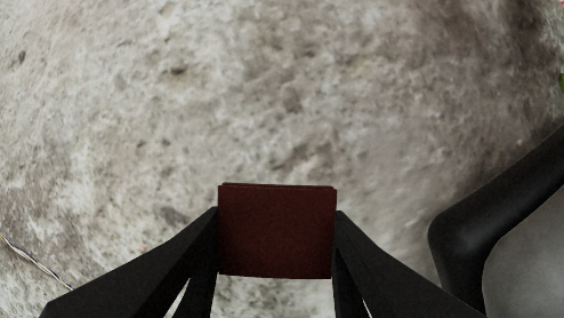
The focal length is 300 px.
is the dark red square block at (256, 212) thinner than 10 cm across Yes.
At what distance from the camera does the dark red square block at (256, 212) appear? It's about 10.6 cm away.
